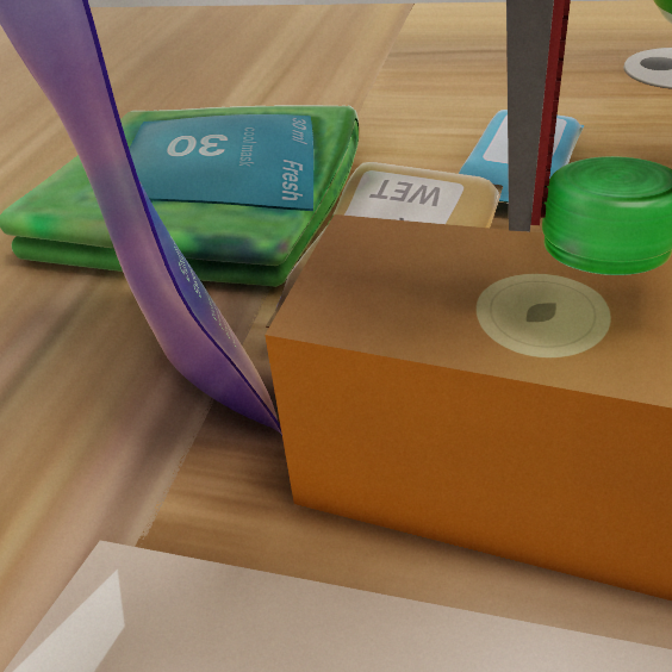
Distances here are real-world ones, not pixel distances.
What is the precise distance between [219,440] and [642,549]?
0.146m

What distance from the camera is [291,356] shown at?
18.1 centimetres

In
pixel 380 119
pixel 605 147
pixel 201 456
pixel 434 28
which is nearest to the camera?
pixel 201 456

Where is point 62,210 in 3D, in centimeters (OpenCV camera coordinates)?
(-13.4, -6.2, 33.3)

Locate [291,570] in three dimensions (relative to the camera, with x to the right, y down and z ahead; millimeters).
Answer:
(-14, 74, 212)

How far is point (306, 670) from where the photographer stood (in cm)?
18.6

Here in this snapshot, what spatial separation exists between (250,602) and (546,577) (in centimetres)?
8.9

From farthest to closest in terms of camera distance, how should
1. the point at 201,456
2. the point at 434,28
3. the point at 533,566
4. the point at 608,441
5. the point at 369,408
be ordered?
1. the point at 434,28
2. the point at 201,456
3. the point at 533,566
4. the point at 369,408
5. the point at 608,441

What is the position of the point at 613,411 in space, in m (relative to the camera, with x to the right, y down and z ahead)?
(0.064, 0.018, 0.158)

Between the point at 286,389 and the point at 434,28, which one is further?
the point at 434,28

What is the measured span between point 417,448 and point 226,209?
0.183 meters

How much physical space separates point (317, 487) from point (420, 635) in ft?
0.177

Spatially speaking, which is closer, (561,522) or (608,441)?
(608,441)

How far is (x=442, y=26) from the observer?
56.2 cm

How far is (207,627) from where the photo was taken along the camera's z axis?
198mm

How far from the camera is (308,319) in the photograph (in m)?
0.182

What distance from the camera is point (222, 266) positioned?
1.043ft

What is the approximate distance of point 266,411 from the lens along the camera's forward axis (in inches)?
9.57

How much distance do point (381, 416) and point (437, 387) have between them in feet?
0.070

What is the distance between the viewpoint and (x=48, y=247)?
0.339 meters

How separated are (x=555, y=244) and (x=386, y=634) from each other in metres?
0.118

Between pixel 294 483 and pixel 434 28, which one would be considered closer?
pixel 294 483

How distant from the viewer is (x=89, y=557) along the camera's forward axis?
0.218 metres
